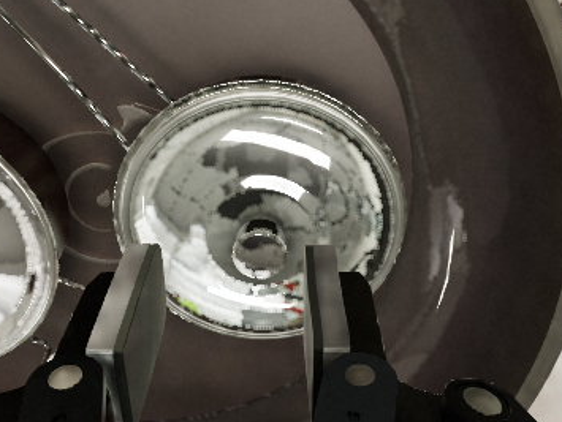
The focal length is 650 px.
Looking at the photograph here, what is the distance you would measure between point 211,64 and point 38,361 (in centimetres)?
15.2

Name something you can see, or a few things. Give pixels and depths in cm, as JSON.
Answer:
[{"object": "small silver saucepan", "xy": [262, 82], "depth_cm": 19.5}]

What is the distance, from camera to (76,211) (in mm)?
245

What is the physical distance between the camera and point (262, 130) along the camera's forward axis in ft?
0.64

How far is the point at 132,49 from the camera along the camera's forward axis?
8.53 inches

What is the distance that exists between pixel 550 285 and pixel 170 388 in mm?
165

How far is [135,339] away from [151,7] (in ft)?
0.42

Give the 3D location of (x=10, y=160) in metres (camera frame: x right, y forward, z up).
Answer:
(-0.088, 0.209, 0.017)

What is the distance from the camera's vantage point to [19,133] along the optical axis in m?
0.22

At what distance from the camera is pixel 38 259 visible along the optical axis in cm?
21.2

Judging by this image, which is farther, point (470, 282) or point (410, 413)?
point (470, 282)

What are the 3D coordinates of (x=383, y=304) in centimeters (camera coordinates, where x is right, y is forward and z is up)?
(4.2, 26.6, -3.8)

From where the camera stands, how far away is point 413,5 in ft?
0.67

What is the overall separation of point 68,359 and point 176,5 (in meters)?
0.14

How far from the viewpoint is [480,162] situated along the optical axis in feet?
0.73

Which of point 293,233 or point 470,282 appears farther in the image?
point 470,282

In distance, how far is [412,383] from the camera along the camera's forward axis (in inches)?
10.35
